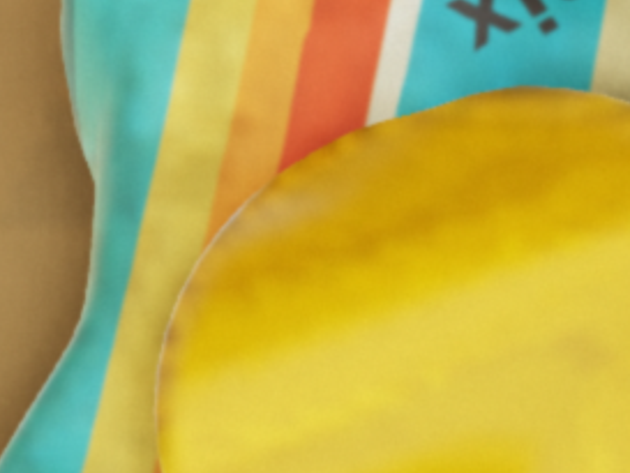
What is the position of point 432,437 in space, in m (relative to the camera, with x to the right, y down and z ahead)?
(0.005, 0.009, 0.089)

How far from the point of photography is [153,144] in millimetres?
99

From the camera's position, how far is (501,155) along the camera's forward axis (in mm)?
92

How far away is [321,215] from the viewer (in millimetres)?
93

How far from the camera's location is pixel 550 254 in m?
0.088

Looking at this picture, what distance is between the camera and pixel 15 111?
130 mm

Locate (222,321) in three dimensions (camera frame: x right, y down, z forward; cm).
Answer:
(-0.4, 0.4, 9.2)

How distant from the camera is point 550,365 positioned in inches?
3.48

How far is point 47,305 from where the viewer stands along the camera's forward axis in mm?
122

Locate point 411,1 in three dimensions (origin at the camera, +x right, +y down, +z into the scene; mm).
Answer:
(5, -12, 96)

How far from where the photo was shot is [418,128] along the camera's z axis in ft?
0.310

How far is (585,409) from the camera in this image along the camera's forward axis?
0.088 meters
